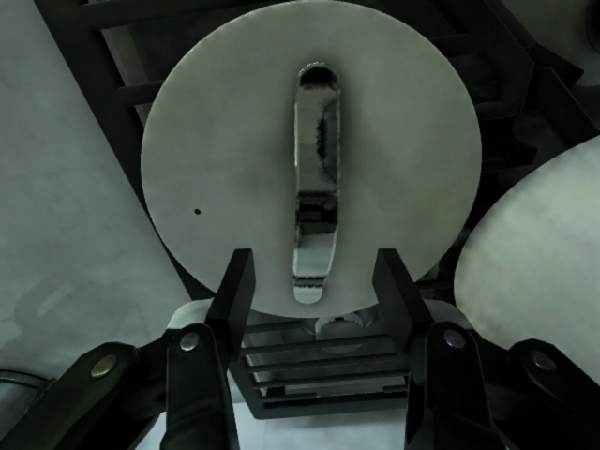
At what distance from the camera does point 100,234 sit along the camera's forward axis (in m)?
0.24

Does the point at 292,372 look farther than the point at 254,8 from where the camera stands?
Yes

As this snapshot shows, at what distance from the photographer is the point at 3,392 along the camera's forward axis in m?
0.34

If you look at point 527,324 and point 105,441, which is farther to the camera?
point 527,324

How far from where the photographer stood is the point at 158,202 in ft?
0.50

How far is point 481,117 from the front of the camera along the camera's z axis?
148mm

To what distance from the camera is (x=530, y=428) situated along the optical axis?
6.9 centimetres

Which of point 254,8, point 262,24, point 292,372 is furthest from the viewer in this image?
point 292,372

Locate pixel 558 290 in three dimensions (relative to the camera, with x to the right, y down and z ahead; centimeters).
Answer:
(11.5, 2.9, 11.3)

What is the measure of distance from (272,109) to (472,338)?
0.12 m

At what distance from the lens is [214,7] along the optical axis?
121 millimetres

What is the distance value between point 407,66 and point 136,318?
36.3 cm

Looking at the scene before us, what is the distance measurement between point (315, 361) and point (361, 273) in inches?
6.05

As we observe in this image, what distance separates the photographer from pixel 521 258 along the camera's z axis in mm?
131

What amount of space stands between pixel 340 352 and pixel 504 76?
303mm

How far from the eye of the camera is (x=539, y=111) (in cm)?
14.9

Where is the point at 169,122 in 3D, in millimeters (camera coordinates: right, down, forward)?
(-67, -52, 129)

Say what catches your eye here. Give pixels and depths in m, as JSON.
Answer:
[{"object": "saucepan lid", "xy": [268, 112], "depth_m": 0.126}]
